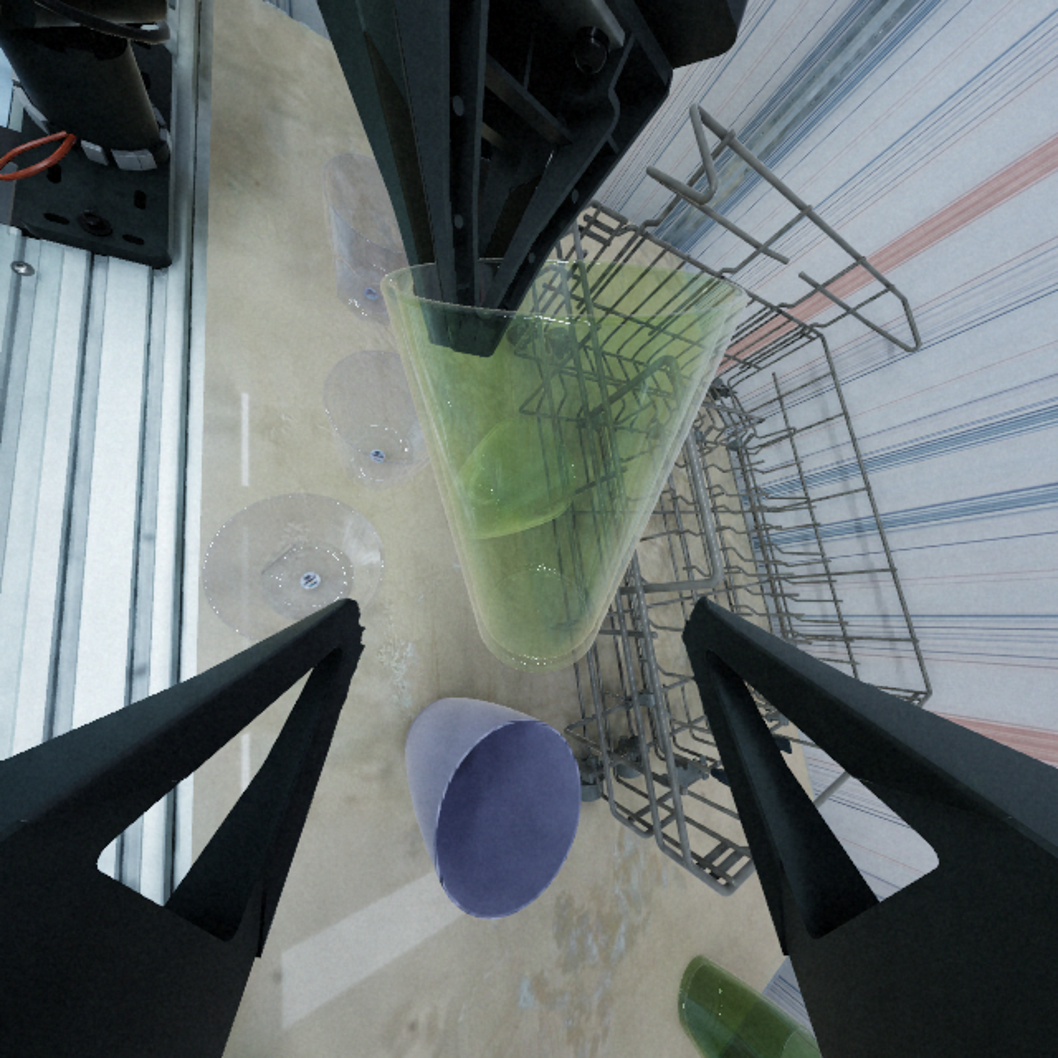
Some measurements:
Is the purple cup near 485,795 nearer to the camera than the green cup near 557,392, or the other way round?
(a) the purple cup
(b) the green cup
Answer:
b
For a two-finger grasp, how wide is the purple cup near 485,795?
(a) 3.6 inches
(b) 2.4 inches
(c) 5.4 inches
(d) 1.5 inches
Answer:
a
